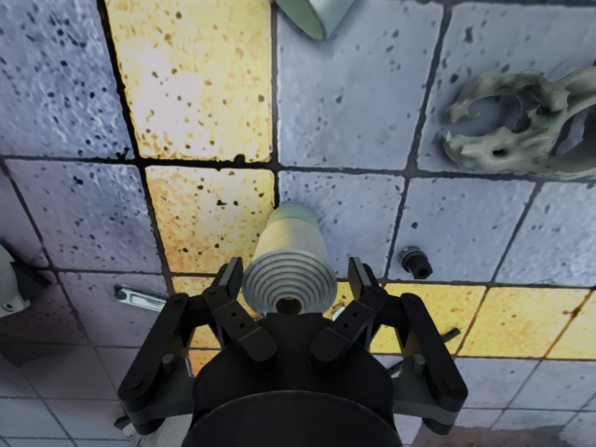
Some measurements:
I'd like the distance from the camera to the black hex fitting @ (413, 258).
[A] 194 millimeters
[B] 287 millimeters
[C] 626 millimeters
[D] 423 millimeters
B
Which of these two is further from the camera: the silver disc @ (261, 291), the silver adjustable wrench @ (142, 297)?
[A] the silver adjustable wrench
[B] the silver disc
A
Determine whether the point at (280, 368) is positioned at a distance of less than 160 millimeters from the camera.
[A] Yes
[B] No
A
How far is the silver adjustable wrench @ (142, 297) from the point at (558, 250)?
[A] 577 millimeters
[B] 1124 millimeters
A
